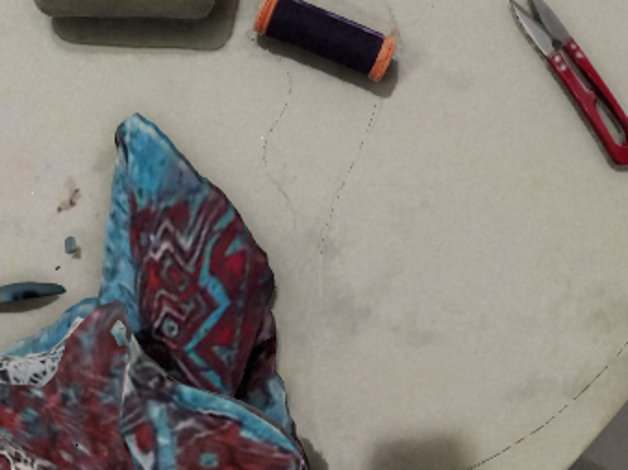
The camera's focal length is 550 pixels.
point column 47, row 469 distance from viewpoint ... 16.9 cm
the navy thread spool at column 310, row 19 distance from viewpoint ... 21.0 cm
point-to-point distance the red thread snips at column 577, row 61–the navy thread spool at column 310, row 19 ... 13.5 cm
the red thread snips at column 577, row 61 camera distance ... 24.3 cm
